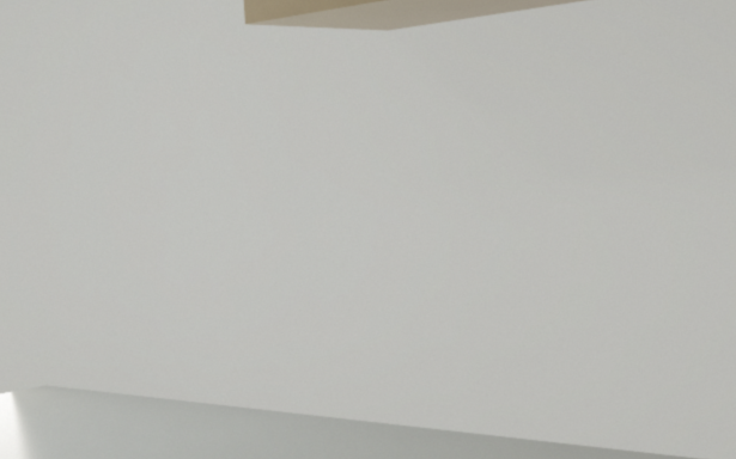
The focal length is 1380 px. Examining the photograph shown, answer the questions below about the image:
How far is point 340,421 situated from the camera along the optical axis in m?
2.294

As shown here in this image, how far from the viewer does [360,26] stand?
6.898 ft

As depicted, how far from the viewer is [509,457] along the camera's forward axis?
6.395 ft

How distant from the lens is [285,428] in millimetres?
2257

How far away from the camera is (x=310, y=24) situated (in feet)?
6.625

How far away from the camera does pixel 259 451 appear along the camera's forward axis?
2085 millimetres

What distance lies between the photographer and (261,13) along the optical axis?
193.4cm

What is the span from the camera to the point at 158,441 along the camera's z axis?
2204 mm

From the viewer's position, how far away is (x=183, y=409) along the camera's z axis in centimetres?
249.7
